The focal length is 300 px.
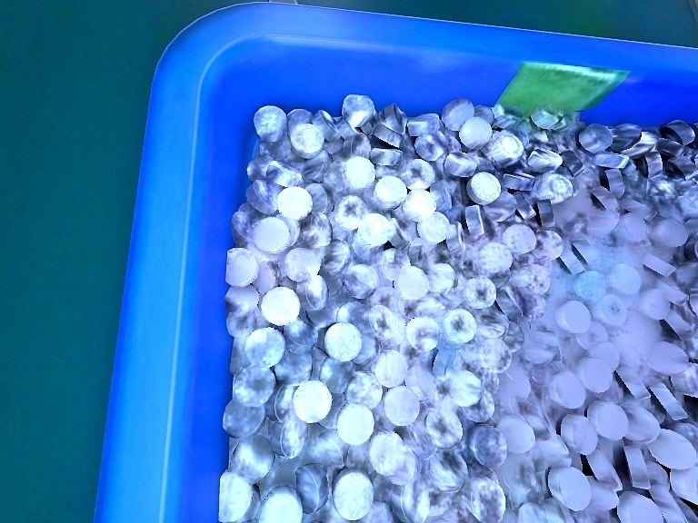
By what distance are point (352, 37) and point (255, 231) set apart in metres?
0.067

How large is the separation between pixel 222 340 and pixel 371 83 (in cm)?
9.6

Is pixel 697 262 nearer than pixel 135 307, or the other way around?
pixel 135 307

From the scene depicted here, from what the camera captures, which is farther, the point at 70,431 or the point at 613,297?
the point at 613,297

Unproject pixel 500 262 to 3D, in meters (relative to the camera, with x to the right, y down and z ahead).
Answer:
(0.054, 0.000, 0.106)

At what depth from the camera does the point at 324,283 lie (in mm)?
97

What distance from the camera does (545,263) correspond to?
0.111 metres

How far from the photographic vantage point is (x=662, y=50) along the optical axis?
0.109 metres

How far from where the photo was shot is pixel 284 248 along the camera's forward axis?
0.094m

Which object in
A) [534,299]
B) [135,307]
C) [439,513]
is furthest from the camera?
[534,299]

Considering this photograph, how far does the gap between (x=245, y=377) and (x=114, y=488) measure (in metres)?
0.033

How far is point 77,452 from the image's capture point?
0.276 feet

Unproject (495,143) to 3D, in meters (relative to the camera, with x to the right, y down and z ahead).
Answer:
(0.056, -0.045, 0.113)

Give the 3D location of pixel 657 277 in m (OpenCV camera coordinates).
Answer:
(0.119, 0.006, 0.114)

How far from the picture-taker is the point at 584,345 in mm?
106

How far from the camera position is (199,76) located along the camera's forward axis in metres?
0.081

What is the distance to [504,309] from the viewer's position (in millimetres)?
103

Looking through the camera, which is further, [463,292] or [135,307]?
[463,292]

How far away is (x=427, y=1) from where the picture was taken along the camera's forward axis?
143mm

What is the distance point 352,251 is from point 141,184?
61mm

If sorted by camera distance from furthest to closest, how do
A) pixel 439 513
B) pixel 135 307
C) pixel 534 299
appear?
pixel 534 299 → pixel 439 513 → pixel 135 307

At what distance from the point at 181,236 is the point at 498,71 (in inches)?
4.44

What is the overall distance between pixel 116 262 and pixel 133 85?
0.227 feet
